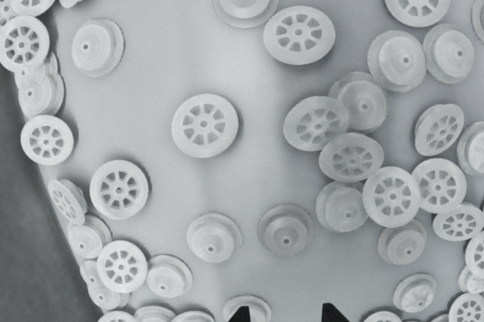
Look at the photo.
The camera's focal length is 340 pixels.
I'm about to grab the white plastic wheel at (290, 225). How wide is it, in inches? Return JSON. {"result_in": 1.1}
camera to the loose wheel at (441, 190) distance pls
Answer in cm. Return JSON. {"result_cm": 14.3}
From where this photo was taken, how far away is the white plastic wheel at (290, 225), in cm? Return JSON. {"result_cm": 15.6}
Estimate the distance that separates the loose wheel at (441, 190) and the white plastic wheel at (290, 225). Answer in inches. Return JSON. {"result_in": 2.9}
